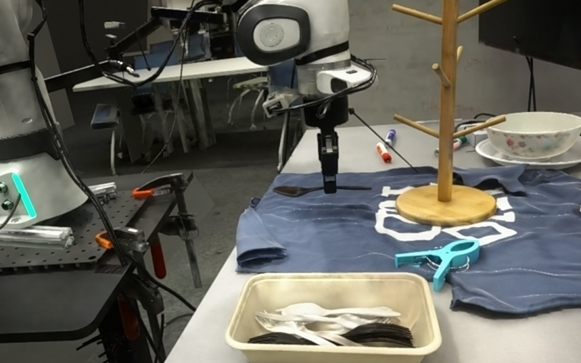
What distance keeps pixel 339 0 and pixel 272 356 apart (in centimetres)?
53.3

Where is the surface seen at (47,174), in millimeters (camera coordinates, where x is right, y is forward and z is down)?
(-399, 750, -11)

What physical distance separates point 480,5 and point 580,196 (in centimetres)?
97.4

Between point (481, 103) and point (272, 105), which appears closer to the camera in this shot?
point (272, 105)

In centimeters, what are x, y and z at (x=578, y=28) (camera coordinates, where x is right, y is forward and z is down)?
(58.6, 106.8, -30.9)

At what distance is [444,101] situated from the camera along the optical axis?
0.806 m

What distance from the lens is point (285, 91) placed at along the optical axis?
81.8 cm

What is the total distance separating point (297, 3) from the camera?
745 millimetres

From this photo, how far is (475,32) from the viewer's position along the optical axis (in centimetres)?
187.5

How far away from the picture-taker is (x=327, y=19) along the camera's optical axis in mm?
750

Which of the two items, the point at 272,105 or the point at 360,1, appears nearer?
the point at 272,105

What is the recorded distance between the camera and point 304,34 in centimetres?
74.4

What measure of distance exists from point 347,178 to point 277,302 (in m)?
0.500

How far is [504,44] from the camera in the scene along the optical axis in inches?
57.46

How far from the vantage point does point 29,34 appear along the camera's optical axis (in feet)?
2.275

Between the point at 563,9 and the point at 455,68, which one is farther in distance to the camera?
the point at 563,9

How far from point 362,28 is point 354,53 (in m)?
0.095

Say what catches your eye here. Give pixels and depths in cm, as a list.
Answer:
- black plastic fork [378, 325]: 53.4 cm
- wooden stand [429, 208]: 84.4 cm
